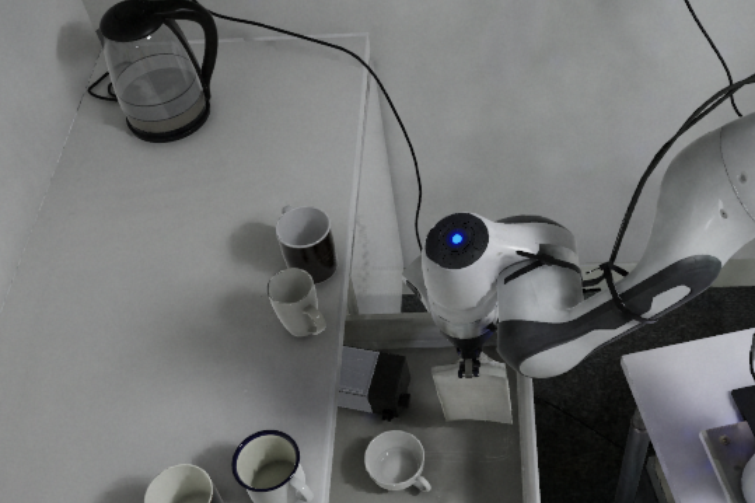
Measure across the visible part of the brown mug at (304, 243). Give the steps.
Actual span ≈ 8.3 cm
Edges: (281, 249), (333, 238)
Span in pixels = √((333 - 281)² + (249 - 238)²) = 53 px
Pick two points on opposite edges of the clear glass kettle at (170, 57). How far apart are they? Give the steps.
Actual span ≈ 20.4 cm
Edges: (110, 77), (218, 42)
Span in pixels = √((218 - 110)² + (77 - 42)²) = 114 px
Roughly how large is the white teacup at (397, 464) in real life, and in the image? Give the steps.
Actual span ≈ 10.3 cm
Edges: (397, 430), (397, 490)
Span in pixels = 490 - 430 = 60 px
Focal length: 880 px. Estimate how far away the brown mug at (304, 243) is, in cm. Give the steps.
Depth = focal length · actual span / span in pixels = 880 · 8.3 / 53 = 137.8 cm
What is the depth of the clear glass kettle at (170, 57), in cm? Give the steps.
Depth = focal length · actual span / span in pixels = 880 · 20.4 / 114 = 157.5 cm
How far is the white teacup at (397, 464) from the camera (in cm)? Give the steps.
Depth = focal length · actual span / span in pixels = 880 · 10.3 / 60 = 151.1 cm
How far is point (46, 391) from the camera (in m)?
1.36
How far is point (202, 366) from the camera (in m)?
1.37
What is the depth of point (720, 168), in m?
0.81
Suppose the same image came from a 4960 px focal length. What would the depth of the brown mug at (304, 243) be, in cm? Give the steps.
Depth = focal length · actual span / span in pixels = 4960 · 8.3 / 53 = 776.8 cm
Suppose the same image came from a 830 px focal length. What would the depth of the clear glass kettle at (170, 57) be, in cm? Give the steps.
Depth = focal length · actual span / span in pixels = 830 · 20.4 / 114 = 148.5 cm
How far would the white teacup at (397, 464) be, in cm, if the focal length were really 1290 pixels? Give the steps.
Depth = focal length · actual span / span in pixels = 1290 · 10.3 / 60 = 221.5 cm
